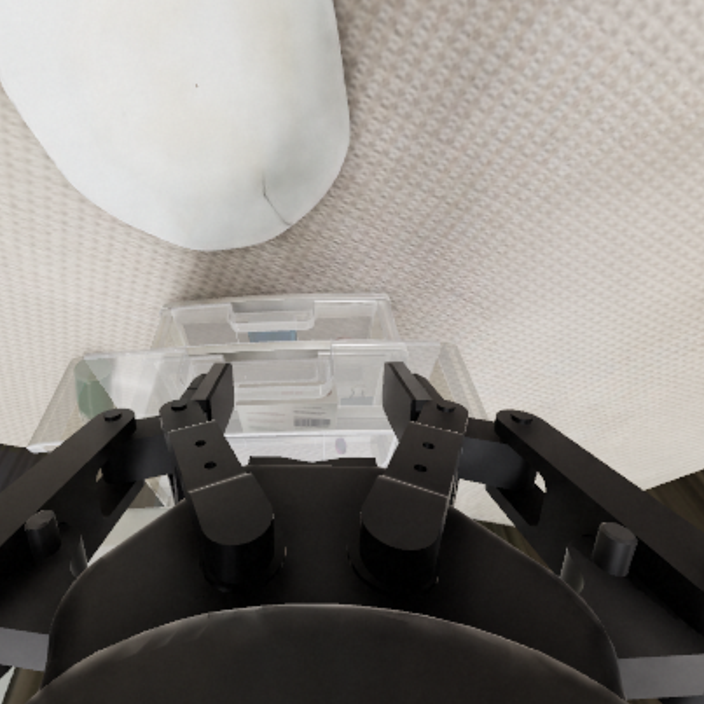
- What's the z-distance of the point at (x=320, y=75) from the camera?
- roughly 0.20 m
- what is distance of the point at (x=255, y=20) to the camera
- roughly 0.18 m
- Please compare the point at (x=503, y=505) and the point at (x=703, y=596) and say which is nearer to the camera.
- the point at (x=703, y=596)
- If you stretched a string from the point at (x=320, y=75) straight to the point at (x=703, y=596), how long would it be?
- roughly 0.24 m
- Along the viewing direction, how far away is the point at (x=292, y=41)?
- roughly 0.18 m
